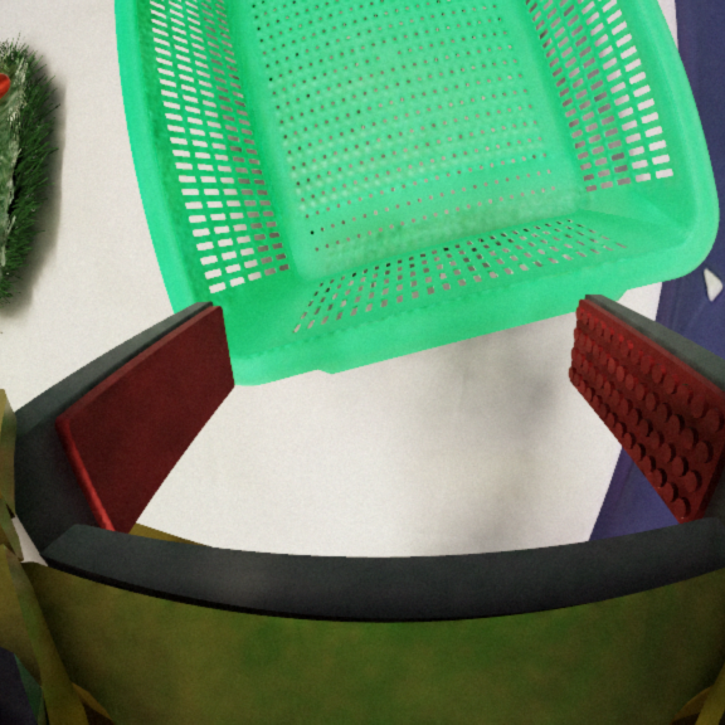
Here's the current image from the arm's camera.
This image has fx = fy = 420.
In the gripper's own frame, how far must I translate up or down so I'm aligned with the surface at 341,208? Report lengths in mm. 28 millimetres up
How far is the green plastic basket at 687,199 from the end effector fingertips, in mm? 159 millimetres
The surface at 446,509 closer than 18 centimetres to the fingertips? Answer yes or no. No
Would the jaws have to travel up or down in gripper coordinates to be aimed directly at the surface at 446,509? Down
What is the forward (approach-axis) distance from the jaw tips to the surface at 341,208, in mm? 172 millimetres
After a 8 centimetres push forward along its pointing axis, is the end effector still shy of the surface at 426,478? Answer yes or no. Yes
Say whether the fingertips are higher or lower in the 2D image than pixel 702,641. Higher
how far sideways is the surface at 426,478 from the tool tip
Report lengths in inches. 0.7 inches to the right
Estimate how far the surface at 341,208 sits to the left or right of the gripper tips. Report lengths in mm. 39 millimetres to the left
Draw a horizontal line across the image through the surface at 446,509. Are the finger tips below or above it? Above
